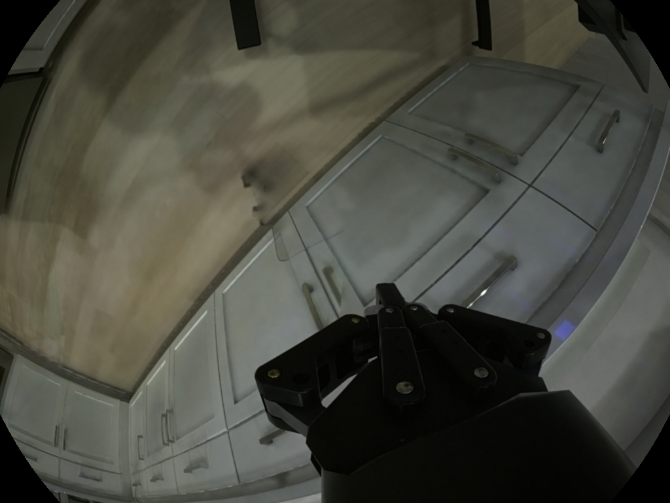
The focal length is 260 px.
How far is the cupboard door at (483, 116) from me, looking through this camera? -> 21.9 in
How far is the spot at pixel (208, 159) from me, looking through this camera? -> 30.9 in
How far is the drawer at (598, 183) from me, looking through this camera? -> 11.3 in
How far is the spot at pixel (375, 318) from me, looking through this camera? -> 4.9 in
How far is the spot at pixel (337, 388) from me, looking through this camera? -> 17.8 in
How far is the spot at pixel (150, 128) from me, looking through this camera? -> 25.0 in
